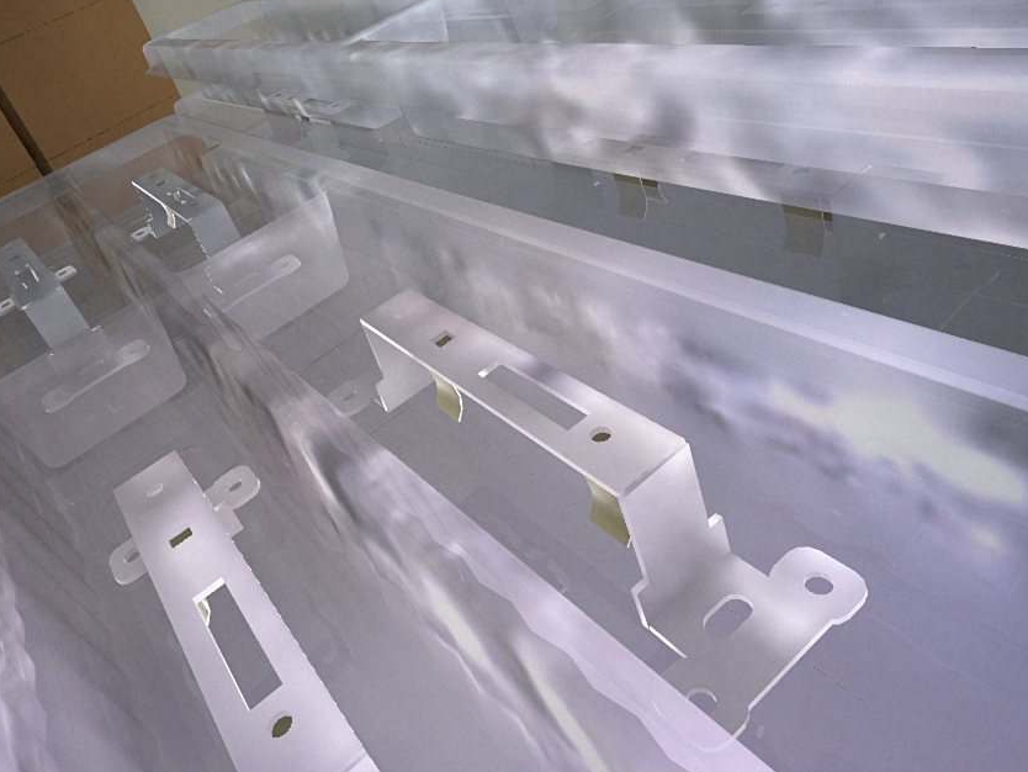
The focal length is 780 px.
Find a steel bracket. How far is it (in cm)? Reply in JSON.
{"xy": [667, 498], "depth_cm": 9.7}
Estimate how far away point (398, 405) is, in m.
0.158
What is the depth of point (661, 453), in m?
0.096
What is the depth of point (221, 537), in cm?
10.9
